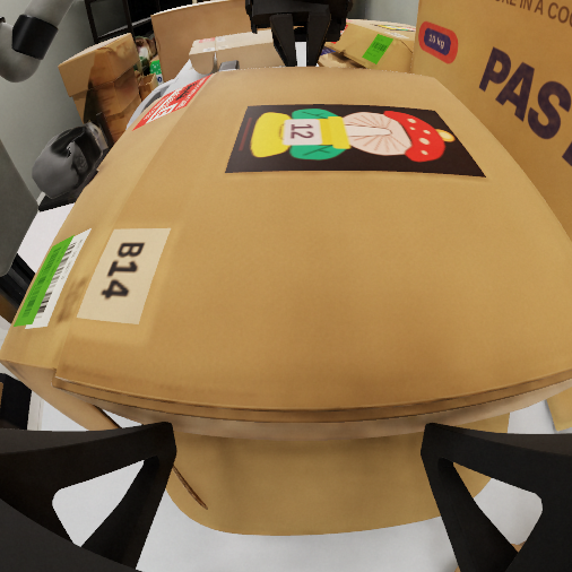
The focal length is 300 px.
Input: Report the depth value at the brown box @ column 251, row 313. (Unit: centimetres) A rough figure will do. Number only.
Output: 8
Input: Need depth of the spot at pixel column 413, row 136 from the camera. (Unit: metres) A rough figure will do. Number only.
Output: 0.14
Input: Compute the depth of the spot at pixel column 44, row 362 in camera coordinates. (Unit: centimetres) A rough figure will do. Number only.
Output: 8
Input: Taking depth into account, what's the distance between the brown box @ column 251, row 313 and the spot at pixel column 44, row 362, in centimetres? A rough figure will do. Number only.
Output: 8
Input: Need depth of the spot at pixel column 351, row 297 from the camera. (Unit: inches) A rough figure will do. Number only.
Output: 3
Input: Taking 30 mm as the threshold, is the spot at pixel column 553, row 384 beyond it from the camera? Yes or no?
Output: Yes
